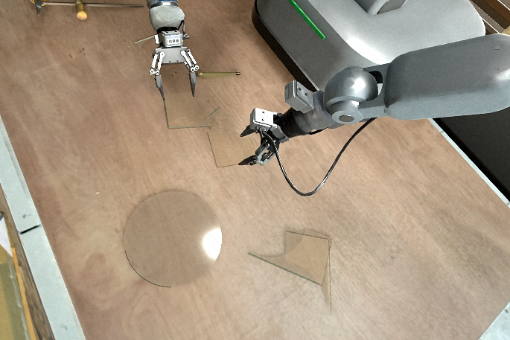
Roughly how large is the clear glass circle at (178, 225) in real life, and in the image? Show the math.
True span ≈ 22.2 cm
Edge pixels: (150, 282), (194, 195)
Apparent span = √((194 − 150)² + (282 − 195)²) = 97 px
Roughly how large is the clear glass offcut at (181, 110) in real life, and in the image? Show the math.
True span ≈ 9.4 cm
Edge pixels: (164, 112), (201, 109)
Apparent span = √((201 − 164)² + (112 − 109)²) = 37 px
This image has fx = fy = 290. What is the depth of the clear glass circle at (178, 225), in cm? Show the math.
Depth = focal length × true span ÷ apparent span = 290 × 22.2 ÷ 97 = 66.4 cm
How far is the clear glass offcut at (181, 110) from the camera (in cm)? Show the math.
Depth = focal length × true span ÷ apparent span = 290 × 9.4 ÷ 37 = 73.7 cm
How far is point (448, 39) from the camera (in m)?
0.790
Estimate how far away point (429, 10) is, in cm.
82.3
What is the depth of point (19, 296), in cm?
48.1
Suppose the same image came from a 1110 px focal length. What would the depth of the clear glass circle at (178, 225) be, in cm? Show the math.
Depth = focal length × true span ÷ apparent span = 1110 × 22.2 ÷ 97 = 254.0 cm
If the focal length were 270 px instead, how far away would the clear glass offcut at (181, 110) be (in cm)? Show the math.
Depth = focal length × true span ÷ apparent span = 270 × 9.4 ÷ 37 = 68.6 cm
